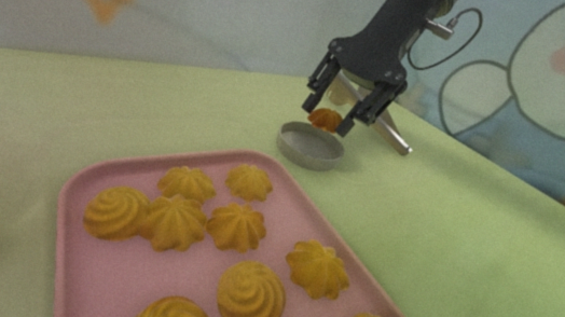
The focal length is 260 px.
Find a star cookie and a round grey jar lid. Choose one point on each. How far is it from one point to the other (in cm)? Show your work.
Star cookie: pixel (326, 120), depth ≈ 27.0 cm
Round grey jar lid: pixel (313, 145), depth ≈ 31.7 cm
Gap in the image plane ≈ 2.3 cm
Depth gap = 31.7 - 27.0 = 4.7 cm
Total distance = √(gap in the image plane² + depth gap²) = √(2.3² + 4.7²) = 5.2 cm
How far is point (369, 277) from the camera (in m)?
0.175
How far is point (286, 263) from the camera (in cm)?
17.6
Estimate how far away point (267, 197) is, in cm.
22.2
